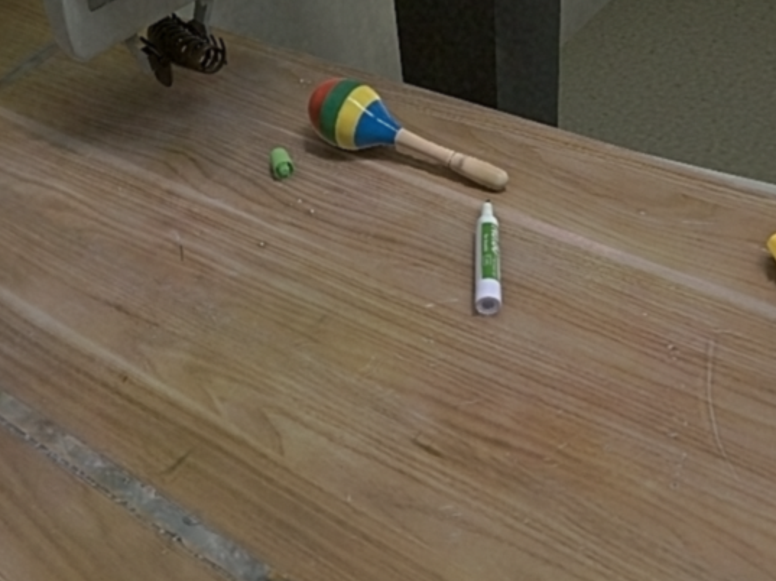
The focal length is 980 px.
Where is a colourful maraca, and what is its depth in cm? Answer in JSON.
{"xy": [364, 125], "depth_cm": 82.1}
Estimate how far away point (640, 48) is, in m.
2.347
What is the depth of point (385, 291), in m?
0.737
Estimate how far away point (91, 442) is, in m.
0.694
